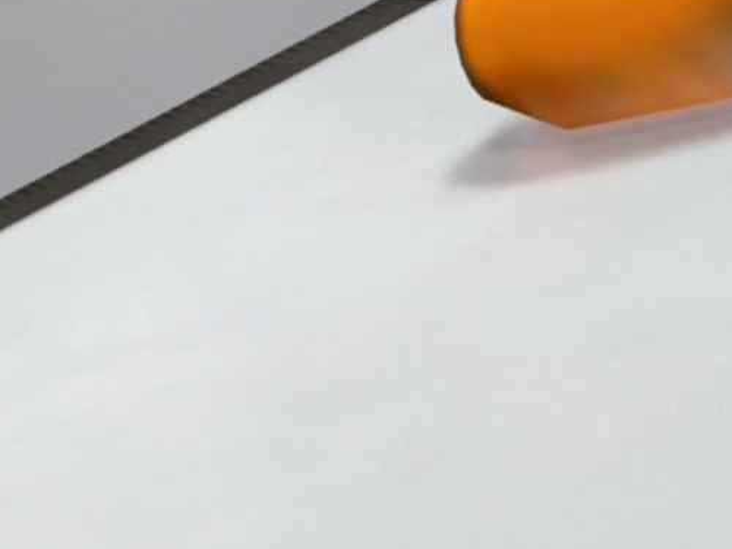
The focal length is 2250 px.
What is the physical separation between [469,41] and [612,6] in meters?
0.026

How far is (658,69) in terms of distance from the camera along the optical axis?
326 mm

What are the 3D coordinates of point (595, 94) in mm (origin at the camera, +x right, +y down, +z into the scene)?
(34, -27, 333)

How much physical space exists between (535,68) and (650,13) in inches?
0.80

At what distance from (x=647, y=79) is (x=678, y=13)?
0.48 inches

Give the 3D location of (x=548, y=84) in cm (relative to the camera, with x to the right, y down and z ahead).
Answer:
(2.7, -2.8, 33.4)

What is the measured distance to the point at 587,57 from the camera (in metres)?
0.329

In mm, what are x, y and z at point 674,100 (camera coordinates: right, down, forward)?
(46, -26, 332)

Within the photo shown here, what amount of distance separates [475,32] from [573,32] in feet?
0.059

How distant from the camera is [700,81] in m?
0.326

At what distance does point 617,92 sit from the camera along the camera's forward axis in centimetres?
33.2

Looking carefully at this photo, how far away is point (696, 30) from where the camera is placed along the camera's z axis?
32.0 cm

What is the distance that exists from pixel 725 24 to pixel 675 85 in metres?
0.014

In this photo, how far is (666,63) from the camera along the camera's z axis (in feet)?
1.066

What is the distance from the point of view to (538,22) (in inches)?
13.01

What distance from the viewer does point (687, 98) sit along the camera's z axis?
33.1cm

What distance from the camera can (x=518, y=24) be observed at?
1.089ft
